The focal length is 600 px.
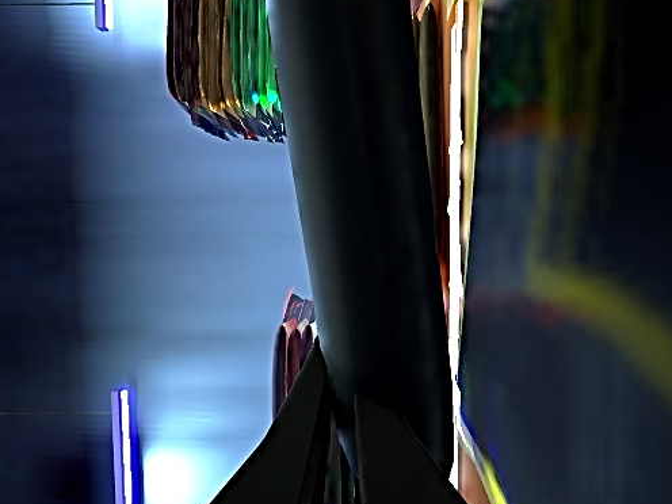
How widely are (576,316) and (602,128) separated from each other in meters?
0.06

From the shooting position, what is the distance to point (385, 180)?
90mm

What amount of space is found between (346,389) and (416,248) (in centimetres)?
2.8

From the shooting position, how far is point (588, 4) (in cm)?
19.2

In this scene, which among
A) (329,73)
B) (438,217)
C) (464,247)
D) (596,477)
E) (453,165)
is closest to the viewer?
(329,73)

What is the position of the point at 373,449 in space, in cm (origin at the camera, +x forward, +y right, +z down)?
(8.4, 0.5, 2.8)

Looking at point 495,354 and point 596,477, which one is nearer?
point 596,477

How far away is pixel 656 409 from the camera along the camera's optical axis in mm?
149

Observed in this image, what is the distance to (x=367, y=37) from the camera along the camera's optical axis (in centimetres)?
8.6

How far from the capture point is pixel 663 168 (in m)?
0.14

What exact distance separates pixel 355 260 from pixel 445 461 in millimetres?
37

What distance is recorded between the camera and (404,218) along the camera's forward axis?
91 mm

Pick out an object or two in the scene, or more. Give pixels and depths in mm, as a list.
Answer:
- flat pack [336, 137]: 90 mm

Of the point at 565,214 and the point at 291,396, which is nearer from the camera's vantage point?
the point at 291,396

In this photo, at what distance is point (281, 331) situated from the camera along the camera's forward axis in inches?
23.47

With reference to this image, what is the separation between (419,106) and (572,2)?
0.14m

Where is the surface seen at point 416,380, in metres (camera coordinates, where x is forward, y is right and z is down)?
(0.095, 0.013, 0.020)

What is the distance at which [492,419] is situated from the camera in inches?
13.00
